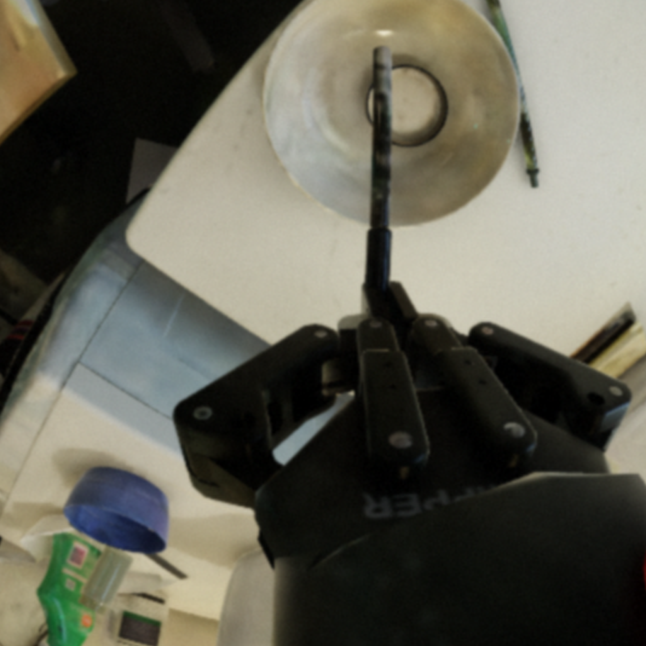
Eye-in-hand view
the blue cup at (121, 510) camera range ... 11 inches
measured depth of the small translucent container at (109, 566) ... 17 inches
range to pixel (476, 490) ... 3 inches
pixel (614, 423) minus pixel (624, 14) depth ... -3 inches
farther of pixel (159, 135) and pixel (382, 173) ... pixel (159, 135)
